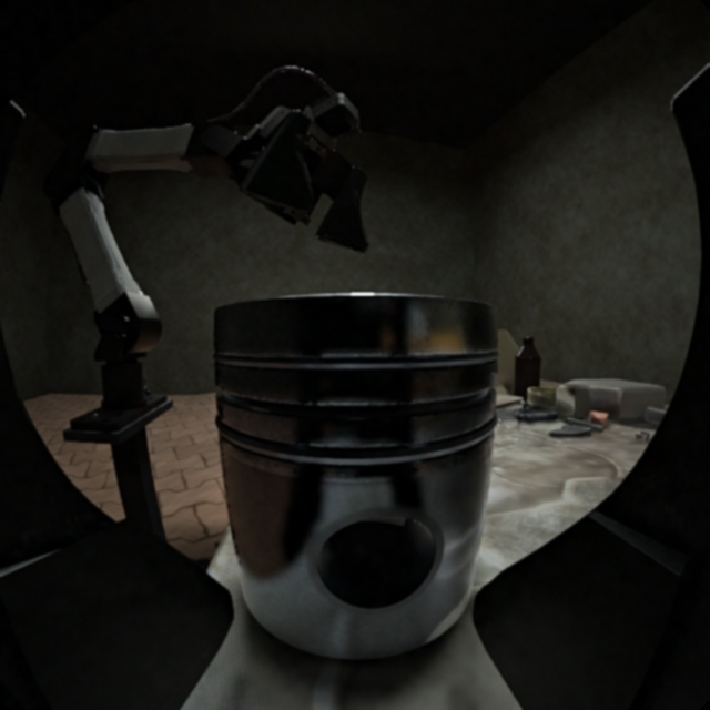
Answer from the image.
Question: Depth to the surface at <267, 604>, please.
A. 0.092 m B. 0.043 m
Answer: A

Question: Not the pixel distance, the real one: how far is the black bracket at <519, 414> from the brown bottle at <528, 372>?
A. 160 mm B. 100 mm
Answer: A

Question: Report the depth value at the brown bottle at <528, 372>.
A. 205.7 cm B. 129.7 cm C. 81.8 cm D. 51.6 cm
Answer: D

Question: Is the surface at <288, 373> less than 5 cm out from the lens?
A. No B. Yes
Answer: A

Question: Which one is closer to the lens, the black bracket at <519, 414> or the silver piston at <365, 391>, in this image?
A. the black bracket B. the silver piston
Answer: B

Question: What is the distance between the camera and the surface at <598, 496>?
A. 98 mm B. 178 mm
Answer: B

